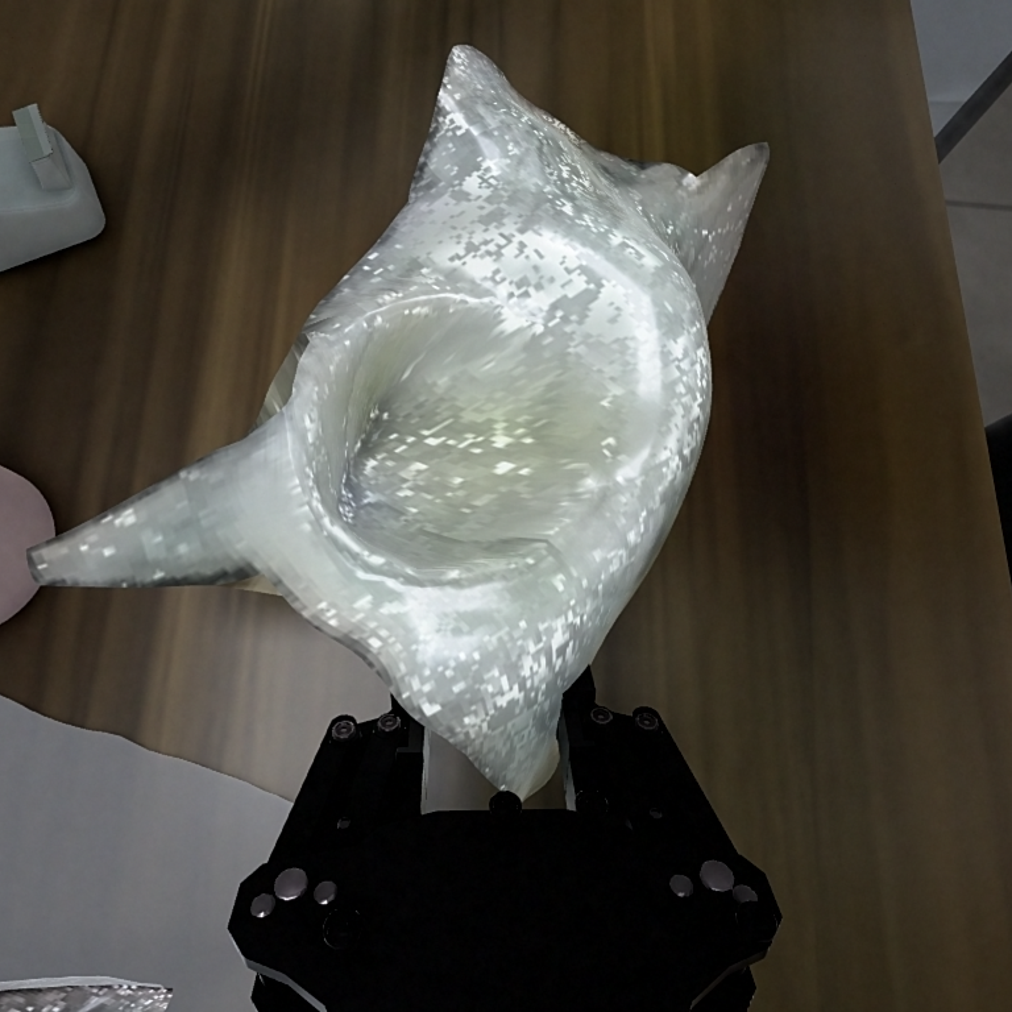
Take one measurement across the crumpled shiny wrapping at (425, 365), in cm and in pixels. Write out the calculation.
Physical span ~ 13.8 cm
Edges: (310, 624), (540, 109)
Span in the image = sqrt((540 - 310)**2 + (624 - 109)**2) = 564 px
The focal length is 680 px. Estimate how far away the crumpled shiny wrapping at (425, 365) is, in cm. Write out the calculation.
Distance = focal length * physical span / span in the image = 680 * 13.8 / 564 = 16.6 cm
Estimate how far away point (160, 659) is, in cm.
30.0
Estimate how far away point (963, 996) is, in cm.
26.8
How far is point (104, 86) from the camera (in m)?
0.381
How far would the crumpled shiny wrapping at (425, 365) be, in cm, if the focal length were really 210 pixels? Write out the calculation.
Distance = focal length * physical span / span in the image = 210 * 13.8 / 564 = 5.1 cm
